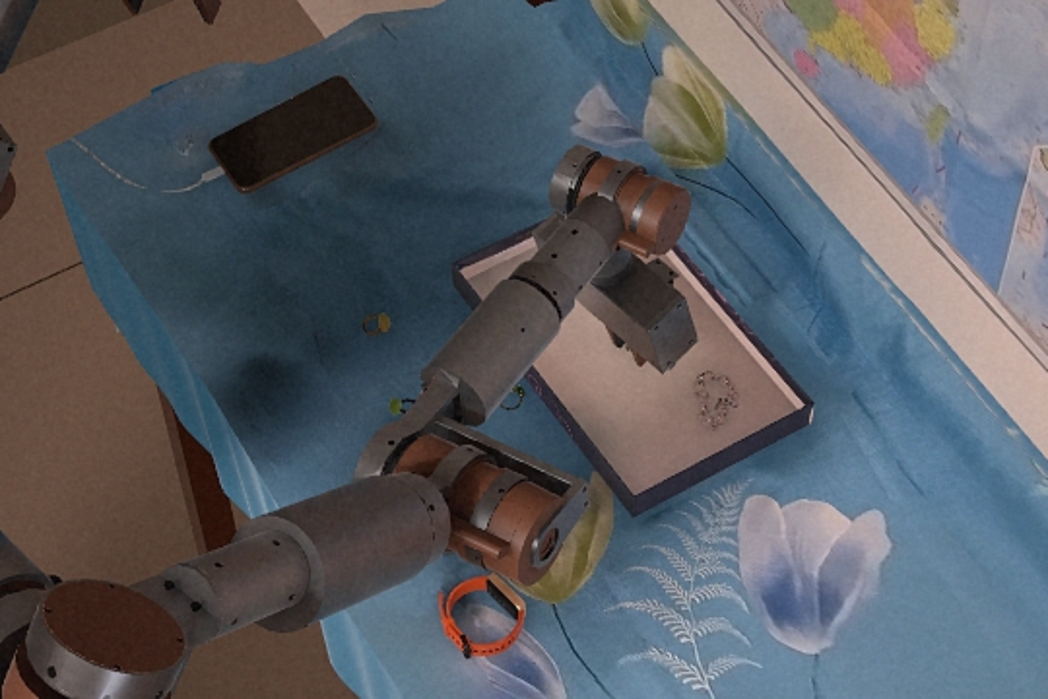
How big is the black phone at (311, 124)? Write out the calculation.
Physical size ≈ 15.6 cm
Opposite edges: (223, 169), (361, 99)
Apparent size = √((361 - 223)² + (169 - 99)²) = 155 px
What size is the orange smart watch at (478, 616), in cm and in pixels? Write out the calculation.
Physical size ≈ 7.0 cm
Opposite edges: (442, 626), (525, 605)
Apparent size = √((525 - 442)² + (626 - 605)²) = 86 px
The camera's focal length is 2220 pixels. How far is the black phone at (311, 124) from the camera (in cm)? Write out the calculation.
Depth = focal length · physical size / apparent size = 2220 · 15.6 / 155 = 223.4 cm
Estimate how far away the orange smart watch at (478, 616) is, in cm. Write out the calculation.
Depth = focal length · physical size / apparent size = 2220 · 7.0 / 86 = 180.7 cm
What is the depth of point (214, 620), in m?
1.259
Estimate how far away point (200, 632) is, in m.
1.250
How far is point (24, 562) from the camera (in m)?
1.273
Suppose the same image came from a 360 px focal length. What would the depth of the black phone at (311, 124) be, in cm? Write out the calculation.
Depth = focal length · physical size / apparent size = 360 · 15.6 / 155 = 36.2 cm
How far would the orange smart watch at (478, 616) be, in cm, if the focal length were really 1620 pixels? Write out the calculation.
Depth = focal length · physical size / apparent size = 1620 · 7.0 / 86 = 131.9 cm
